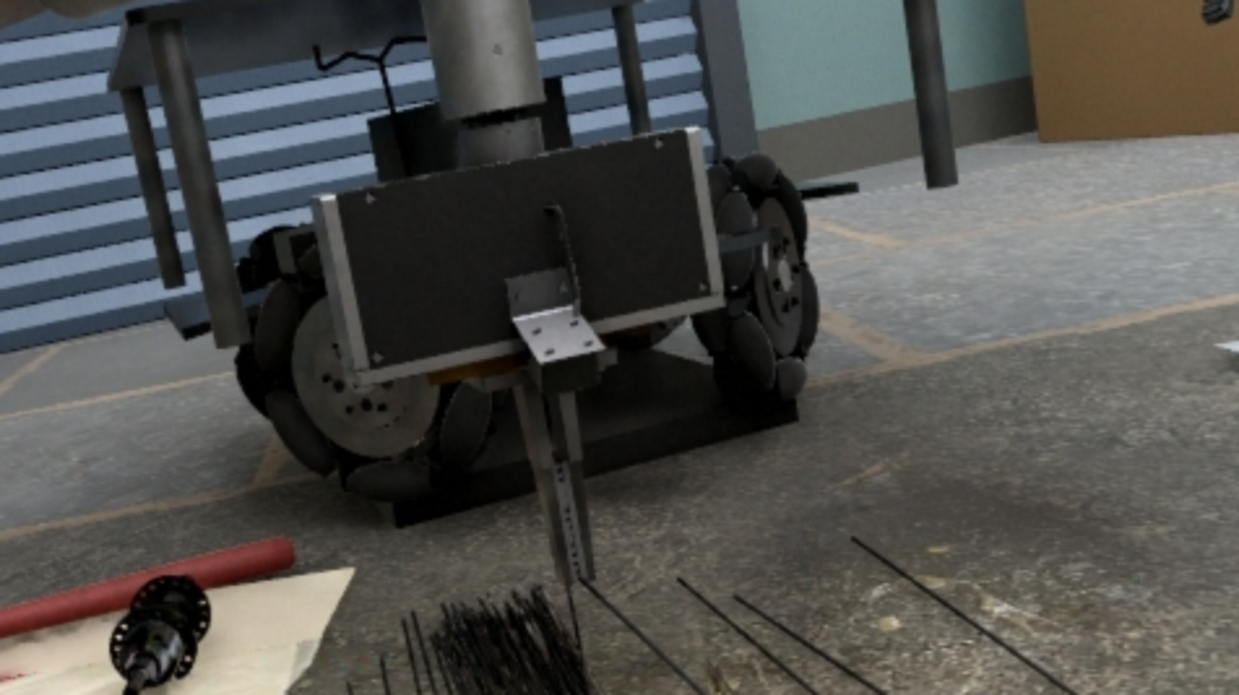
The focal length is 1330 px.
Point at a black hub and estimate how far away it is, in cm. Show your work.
Position in the image: (167, 631)
Endpoints: (124, 616), (194, 659)
Apparent size = sqrt((194 - 124)**2 + (659 - 616)**2) = 82 px
Physical size ~ 4.0 cm
Distance from the camera = focal length * physical size / apparent size = 1330 * 4.0 / 82 = 64.9 cm
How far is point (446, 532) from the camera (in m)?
0.838
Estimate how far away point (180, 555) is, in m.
0.894
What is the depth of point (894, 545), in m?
0.679
